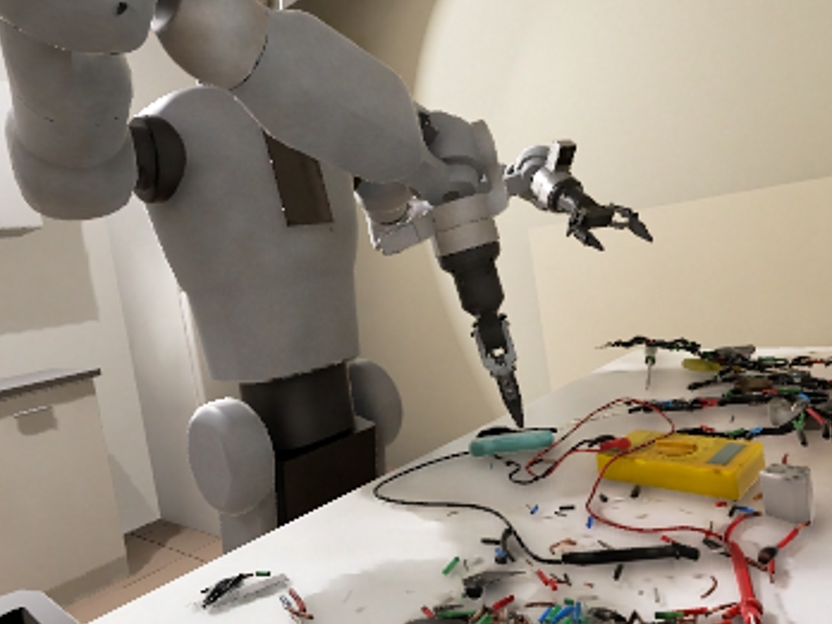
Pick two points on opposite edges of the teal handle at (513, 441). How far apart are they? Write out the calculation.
True span ≈ 9.4 cm
Edges: (468, 447), (554, 437)
Apparent span = √((554 − 468)² + (447 − 437)²) = 87 px
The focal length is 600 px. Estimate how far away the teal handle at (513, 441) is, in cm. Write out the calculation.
Distance from the camera = focal length × true span / apparent span = 600 × 9.4 / 87 = 64.8 cm
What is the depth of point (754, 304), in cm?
199.7
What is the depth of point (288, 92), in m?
0.45
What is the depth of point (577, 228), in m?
0.98
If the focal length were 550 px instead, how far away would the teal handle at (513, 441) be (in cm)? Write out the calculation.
Distance from the camera = focal length × true span / apparent span = 550 × 9.4 / 87 = 59.4 cm
